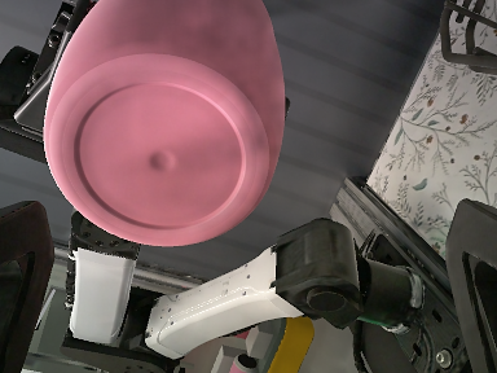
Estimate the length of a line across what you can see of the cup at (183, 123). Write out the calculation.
True size ≈ 5.9 cm
Edges: (44, 123), (284, 123)
Size in the image = 284 - 44 = 240 px
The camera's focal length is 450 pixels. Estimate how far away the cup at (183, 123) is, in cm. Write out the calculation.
Distance from the camera = focal length * true size / size in the image = 450 * 5.9 / 240 = 11.1 cm
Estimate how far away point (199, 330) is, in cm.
49.6
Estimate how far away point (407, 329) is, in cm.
45.0
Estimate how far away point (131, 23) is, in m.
0.107
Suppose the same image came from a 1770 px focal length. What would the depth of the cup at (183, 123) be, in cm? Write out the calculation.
Distance from the camera = focal length * true size / size in the image = 1770 * 5.9 / 240 = 43.5 cm
